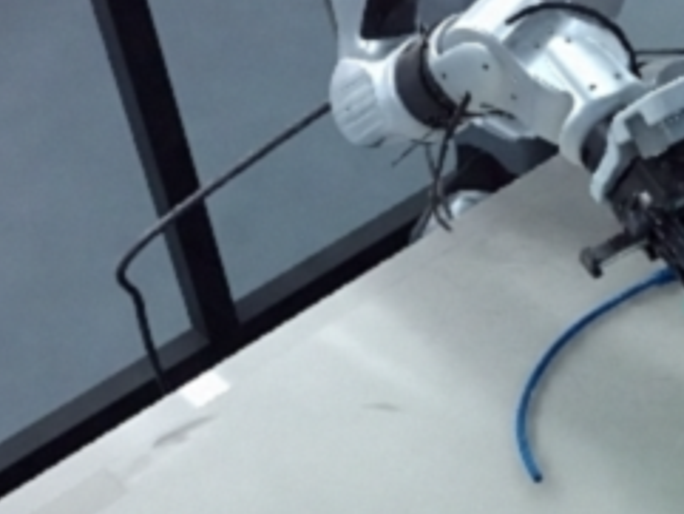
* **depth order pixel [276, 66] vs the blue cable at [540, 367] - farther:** pixel [276, 66]
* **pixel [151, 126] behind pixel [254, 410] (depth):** 93 centimetres
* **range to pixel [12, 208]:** 261 centimetres
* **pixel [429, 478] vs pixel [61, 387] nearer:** pixel [429, 478]
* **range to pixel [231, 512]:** 87 centimetres
